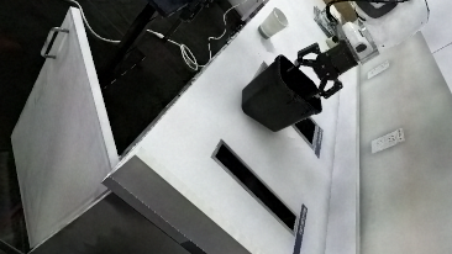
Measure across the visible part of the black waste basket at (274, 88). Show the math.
Actual size ≈ 20.4 cm
Opposite edges: (259, 123), (307, 75)
Size in the image = √((307 - 259)² + (123 - 75)²) = 68 px
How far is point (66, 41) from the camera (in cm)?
66.1
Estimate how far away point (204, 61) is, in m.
2.257
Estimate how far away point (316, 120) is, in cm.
118.7
